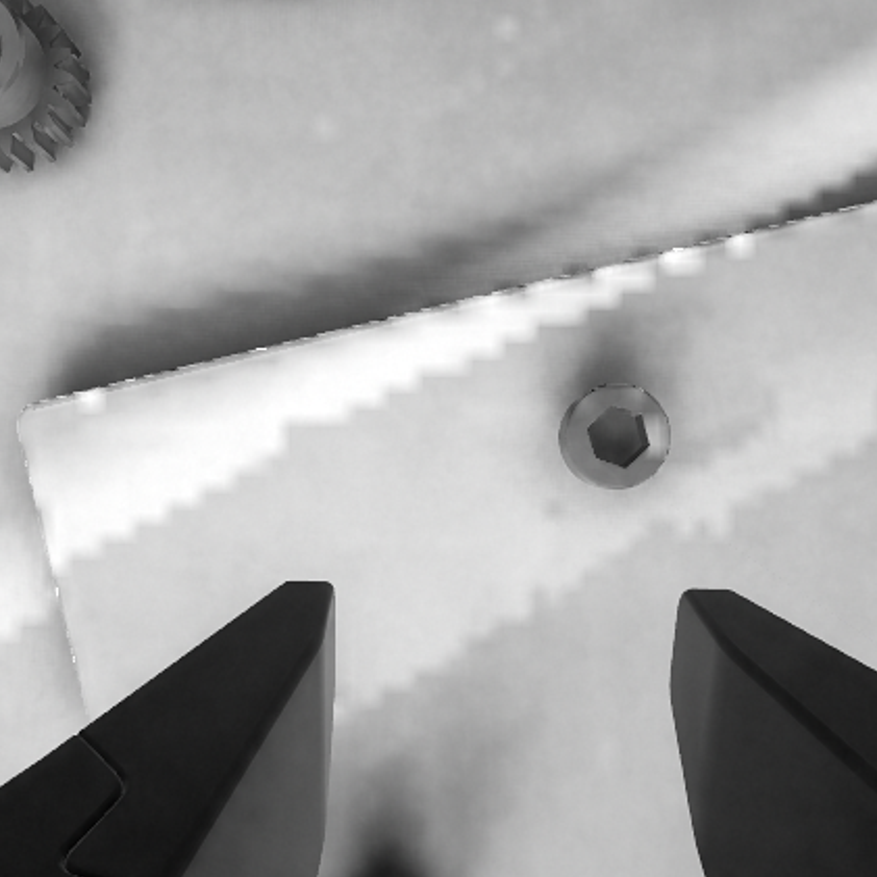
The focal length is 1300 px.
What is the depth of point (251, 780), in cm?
7.3
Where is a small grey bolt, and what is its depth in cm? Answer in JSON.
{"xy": [592, 448], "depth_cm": 15.8}
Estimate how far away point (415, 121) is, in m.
0.18
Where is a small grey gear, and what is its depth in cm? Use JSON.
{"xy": [3, 103], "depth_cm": 16.7}
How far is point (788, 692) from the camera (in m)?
0.08
